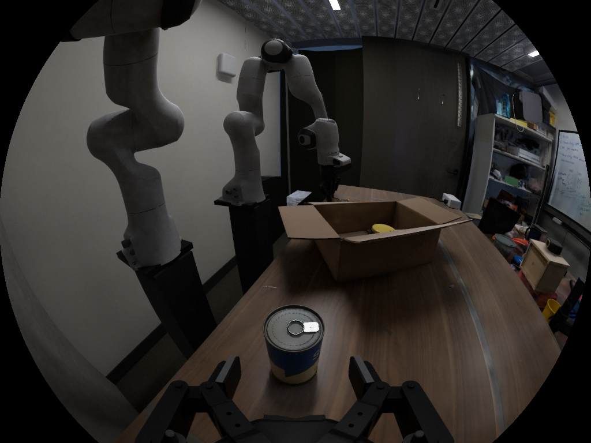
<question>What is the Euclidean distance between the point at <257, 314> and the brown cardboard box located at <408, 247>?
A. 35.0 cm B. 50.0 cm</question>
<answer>A</answer>
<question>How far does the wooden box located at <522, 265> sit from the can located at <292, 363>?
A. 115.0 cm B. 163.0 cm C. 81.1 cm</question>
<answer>C</answer>
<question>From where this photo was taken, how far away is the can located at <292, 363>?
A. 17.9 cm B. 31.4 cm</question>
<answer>A</answer>
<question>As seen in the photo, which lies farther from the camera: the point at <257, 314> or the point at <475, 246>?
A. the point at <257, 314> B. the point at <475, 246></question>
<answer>B</answer>
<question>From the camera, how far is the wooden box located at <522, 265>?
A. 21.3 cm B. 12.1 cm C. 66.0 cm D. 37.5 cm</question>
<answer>D</answer>
